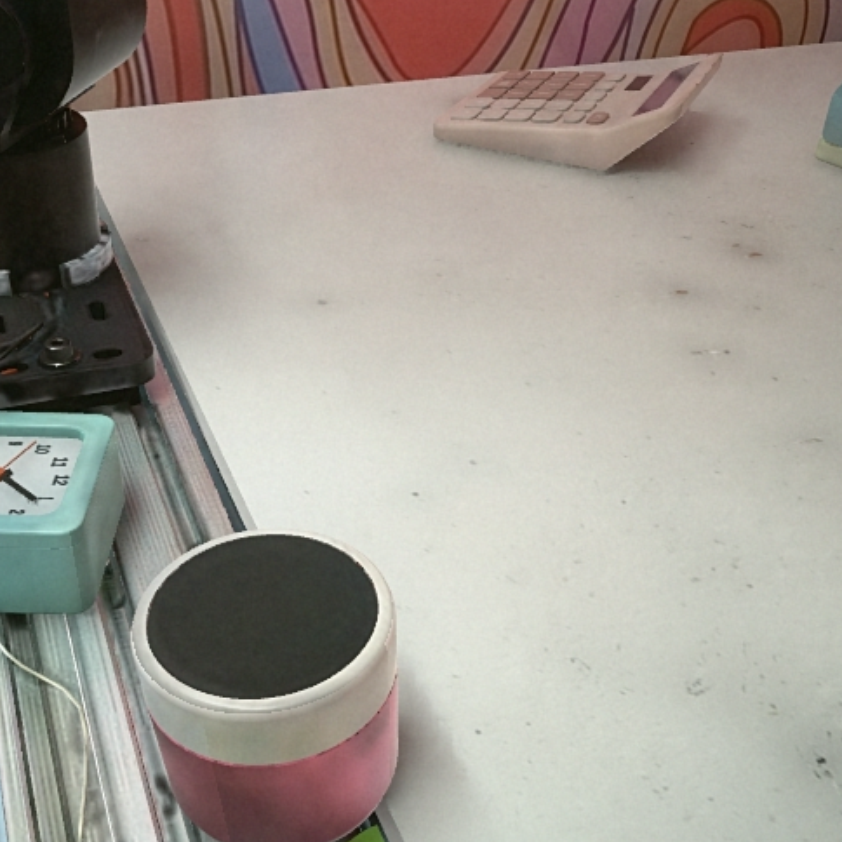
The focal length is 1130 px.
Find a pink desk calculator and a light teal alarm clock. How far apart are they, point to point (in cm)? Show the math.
Pink desk calculator: at (627, 108), depth ≈ 64.3 cm
Light teal alarm clock: at (46, 529), depth ≈ 32.6 cm
Gap in the image plane ≈ 33.8 cm
Depth gap = 64.3 - 32.6 = 31.7 cm
Distance = sqrt(gap in the image plane^2 + depth gap^2) = sqrt(33.8^2 + 31.7^2) = 46.3 cm
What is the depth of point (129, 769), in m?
0.300
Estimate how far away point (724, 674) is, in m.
0.328
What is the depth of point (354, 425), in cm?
42.7
